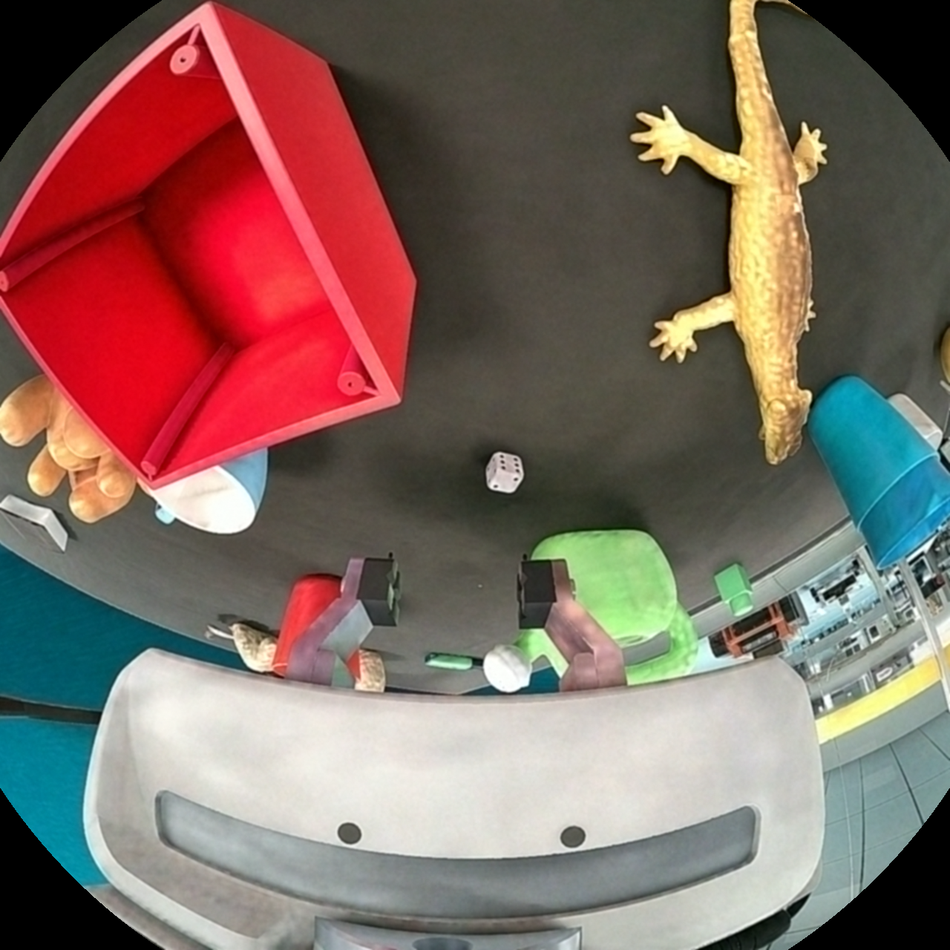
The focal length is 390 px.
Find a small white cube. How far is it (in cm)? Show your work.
Position in the image: (504, 469)
Edge pixels: (500, 491), (508, 454)
Size in the image = sqrt((508 - 500)^2 + (491 - 454)^2) = 38 px
Actual size: about 2.1 cm
Distance from the camera = focal length * actual size / size in the image = 390 * 2.1 / 38 = 21.6 cm
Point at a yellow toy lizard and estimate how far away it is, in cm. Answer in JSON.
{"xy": [774, 231], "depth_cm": 9.4}
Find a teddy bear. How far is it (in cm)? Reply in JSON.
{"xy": [254, 657], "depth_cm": 39.6}
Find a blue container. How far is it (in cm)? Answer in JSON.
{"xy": [896, 518], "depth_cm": 12.0}
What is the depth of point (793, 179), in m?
0.08
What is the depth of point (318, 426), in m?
0.09
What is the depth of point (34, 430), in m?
0.11
